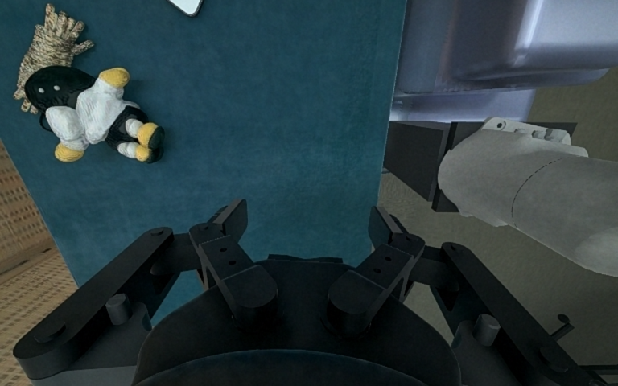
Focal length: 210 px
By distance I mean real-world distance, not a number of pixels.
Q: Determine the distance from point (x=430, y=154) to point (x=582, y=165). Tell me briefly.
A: Point (x=430, y=154) and point (x=582, y=165) are 21.4 cm apart.
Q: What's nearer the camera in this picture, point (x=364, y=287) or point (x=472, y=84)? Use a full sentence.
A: Of point (x=364, y=287) and point (x=472, y=84), the camera is closer to point (x=364, y=287).
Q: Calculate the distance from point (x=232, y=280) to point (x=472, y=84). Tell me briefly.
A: The straight-line distance between point (x=232, y=280) and point (x=472, y=84) is 59.5 cm.
